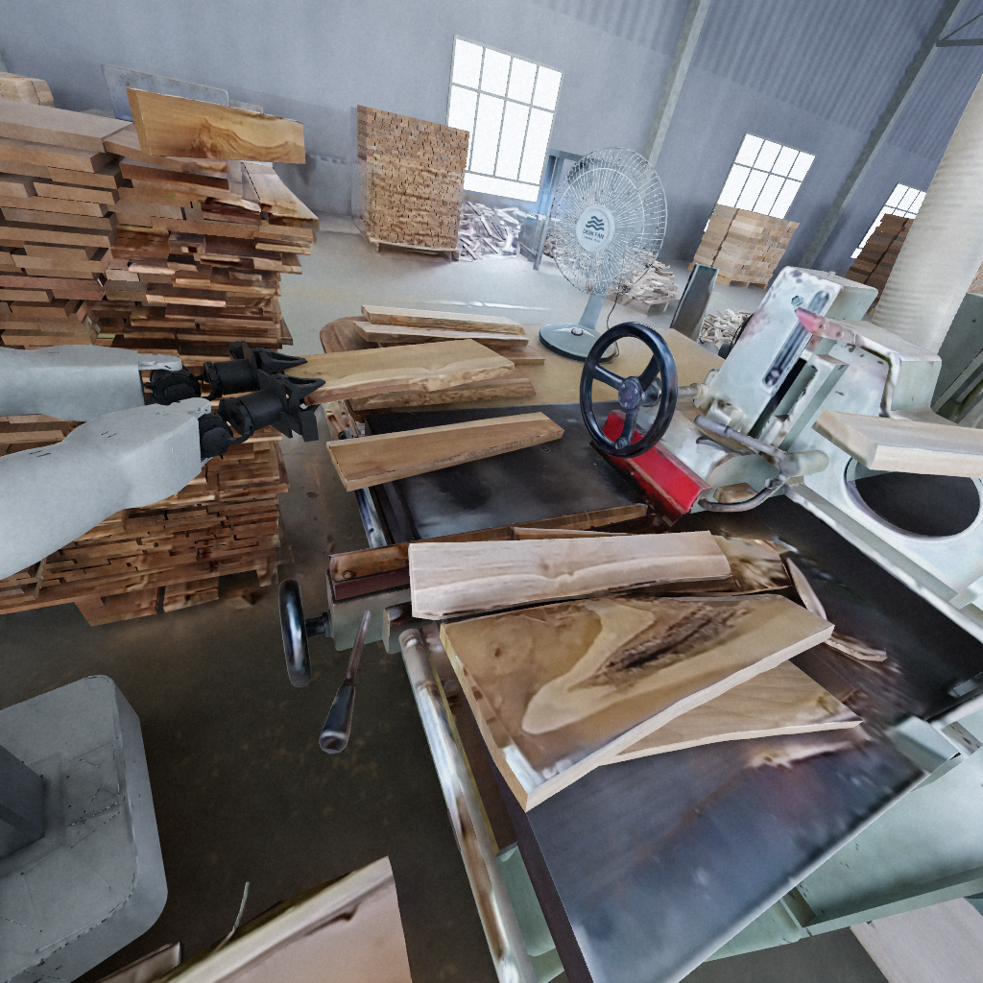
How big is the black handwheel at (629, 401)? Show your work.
Real size ≈ 21.9 cm
Edges: (629, 321), (629, 457)
Size in pixels = 457 − 321 = 136 px
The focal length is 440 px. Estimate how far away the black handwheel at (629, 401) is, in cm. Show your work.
Depth = focal length × real size / size in pixels = 440 × 21.9 / 136 = 70.9 cm
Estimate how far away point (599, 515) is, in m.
0.756
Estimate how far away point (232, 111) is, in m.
0.803
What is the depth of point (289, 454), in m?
2.178
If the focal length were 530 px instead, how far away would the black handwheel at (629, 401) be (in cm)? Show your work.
Depth = focal length × real size / size in pixels = 530 × 21.9 / 136 = 85.3 cm
